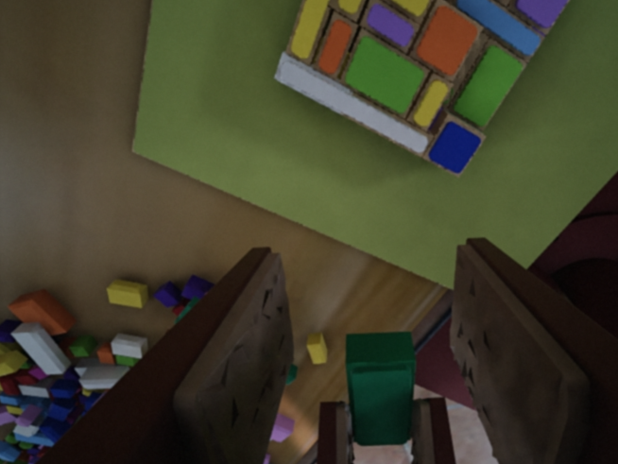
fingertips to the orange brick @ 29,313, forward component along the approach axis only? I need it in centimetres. 10.4 cm
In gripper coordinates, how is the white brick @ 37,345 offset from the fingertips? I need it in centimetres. left by 17.5 cm / down by 7.8 cm / forward by 10.0 cm
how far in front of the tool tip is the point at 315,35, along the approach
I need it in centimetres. 6.1 cm
